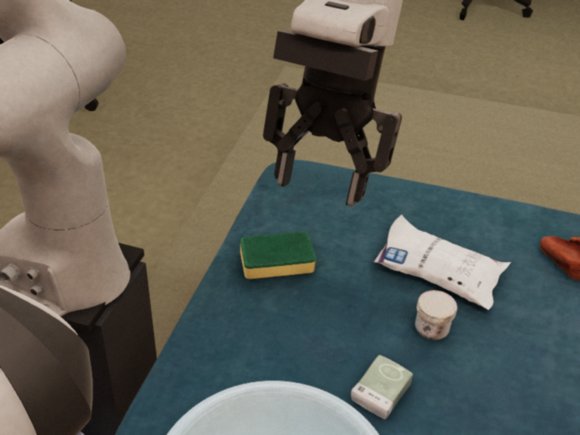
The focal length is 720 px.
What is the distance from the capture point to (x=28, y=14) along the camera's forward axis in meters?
0.825

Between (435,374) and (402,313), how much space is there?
11.4 centimetres

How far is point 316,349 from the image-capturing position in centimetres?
98.9

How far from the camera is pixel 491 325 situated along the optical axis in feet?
3.401

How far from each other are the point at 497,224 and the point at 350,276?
0.965ft

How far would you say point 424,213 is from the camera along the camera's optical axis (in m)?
1.235

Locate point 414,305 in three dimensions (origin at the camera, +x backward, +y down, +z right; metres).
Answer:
(-1.062, 0.131, 0.185)

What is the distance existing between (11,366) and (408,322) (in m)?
0.774

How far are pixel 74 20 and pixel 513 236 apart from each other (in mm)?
767

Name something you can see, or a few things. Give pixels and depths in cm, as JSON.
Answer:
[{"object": "green soap box", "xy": [382, 382], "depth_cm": 91.9}, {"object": "white detergent pouch", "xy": [436, 268], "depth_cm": 108.2}, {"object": "jar", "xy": [439, 330], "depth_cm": 99.7}]

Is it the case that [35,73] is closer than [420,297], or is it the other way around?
[35,73]

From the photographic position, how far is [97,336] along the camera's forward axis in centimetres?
102.5

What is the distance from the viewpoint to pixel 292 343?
995 mm

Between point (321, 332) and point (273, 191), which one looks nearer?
point (321, 332)

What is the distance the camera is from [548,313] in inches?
41.74

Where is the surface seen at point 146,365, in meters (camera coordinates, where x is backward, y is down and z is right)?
(-1.217, 0.252, -0.243)

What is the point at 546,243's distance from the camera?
45.55 inches

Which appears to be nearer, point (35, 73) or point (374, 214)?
point (35, 73)
